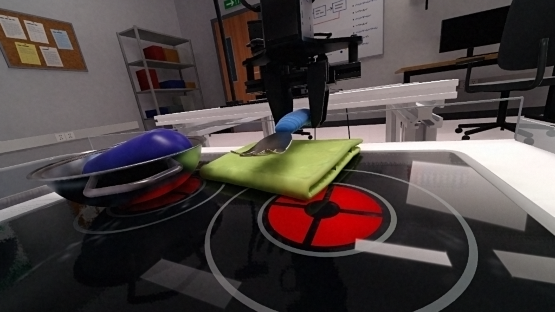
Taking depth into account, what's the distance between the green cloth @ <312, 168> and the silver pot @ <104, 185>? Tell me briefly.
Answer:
approx 10.6 centimeters
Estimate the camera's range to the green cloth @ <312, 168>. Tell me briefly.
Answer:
The green cloth @ <312, 168> sits about 12.1 centimeters away.
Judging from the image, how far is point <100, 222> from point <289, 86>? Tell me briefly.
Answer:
Around 15.6 centimeters, point to point.
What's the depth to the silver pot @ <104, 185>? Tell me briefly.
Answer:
It's roughly 10.1 centimeters from the lens.
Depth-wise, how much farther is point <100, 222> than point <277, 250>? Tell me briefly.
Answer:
It's 3.7 centimeters deeper.
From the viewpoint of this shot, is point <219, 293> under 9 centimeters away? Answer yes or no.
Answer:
yes
